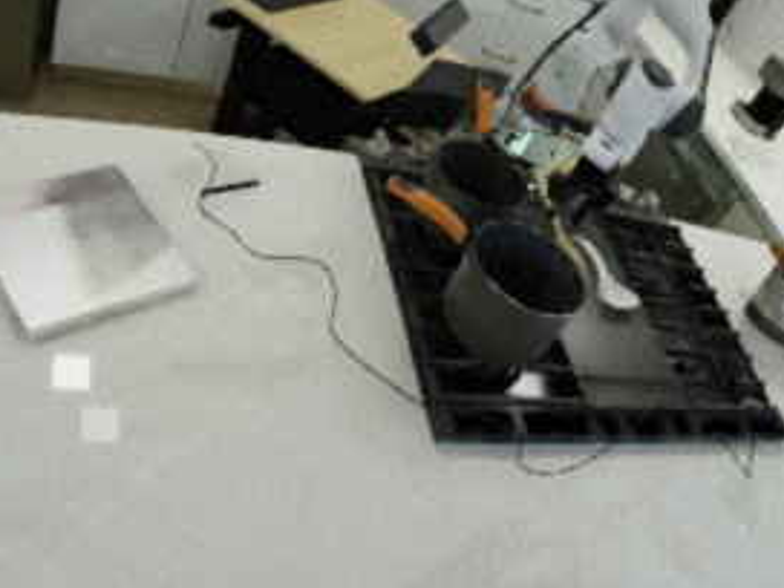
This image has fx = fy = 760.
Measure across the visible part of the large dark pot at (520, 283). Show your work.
True size ≈ 32.2 cm
Edge pixels: (393, 176), (556, 338)
Size in pixels = sqrt((556 - 393)^2 + (338 - 176)^2) = 230 px
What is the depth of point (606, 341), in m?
1.253
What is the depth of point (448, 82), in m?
1.750
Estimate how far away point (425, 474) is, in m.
0.987
